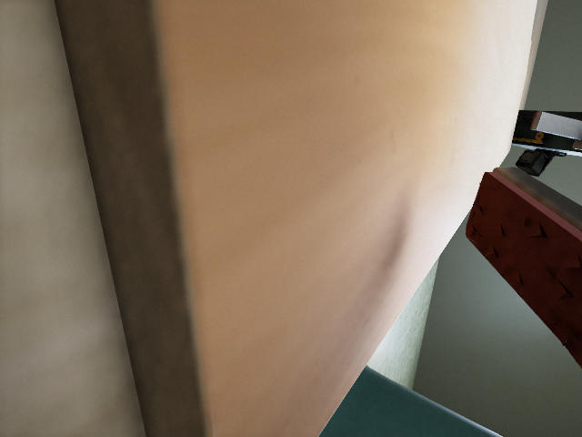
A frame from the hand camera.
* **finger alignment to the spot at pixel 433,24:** right by 34mm, up by 36mm
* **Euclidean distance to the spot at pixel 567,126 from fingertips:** 403mm
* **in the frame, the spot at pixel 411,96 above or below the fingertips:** above
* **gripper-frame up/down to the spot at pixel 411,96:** up by 22mm
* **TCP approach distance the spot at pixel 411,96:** 8mm
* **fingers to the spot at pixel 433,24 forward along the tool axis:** 19mm
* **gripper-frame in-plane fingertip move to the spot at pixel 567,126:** right by 293mm, down by 56mm
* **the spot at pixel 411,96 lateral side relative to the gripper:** right
